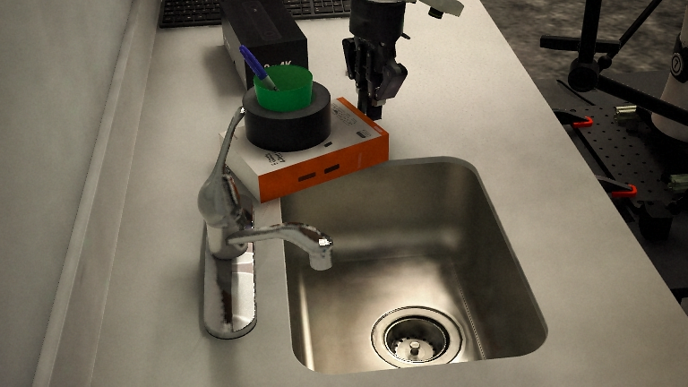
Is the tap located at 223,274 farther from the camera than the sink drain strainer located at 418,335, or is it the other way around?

the sink drain strainer

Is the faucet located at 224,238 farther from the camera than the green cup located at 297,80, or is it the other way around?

the green cup

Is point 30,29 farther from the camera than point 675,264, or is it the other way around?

point 675,264

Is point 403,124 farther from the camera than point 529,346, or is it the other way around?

point 403,124

